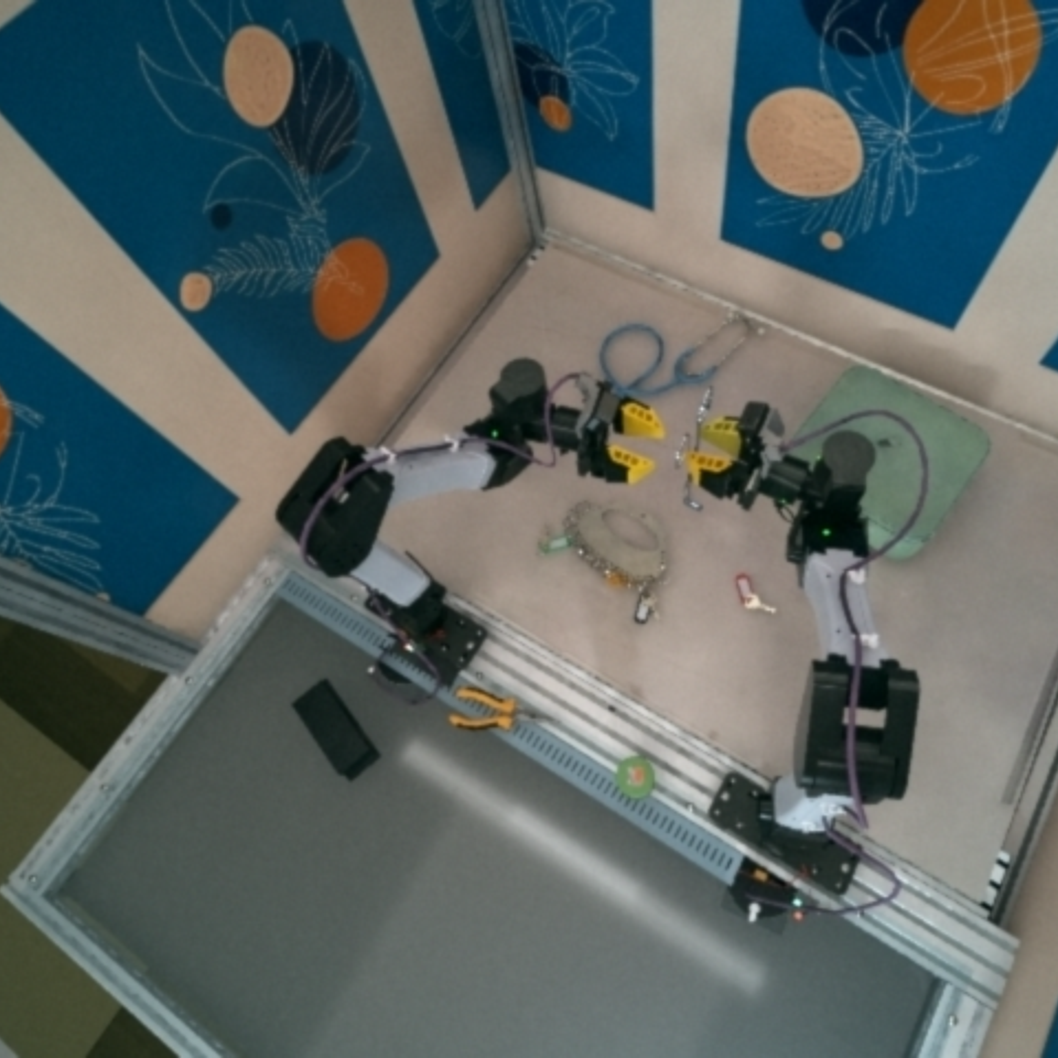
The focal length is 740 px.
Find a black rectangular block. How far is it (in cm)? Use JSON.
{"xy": [333, 741], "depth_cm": 107.3}
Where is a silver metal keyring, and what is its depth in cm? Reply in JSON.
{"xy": [638, 560], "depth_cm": 117.2}
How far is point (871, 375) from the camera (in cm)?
117.3
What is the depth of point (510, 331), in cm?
138.4
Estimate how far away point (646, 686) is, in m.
1.10
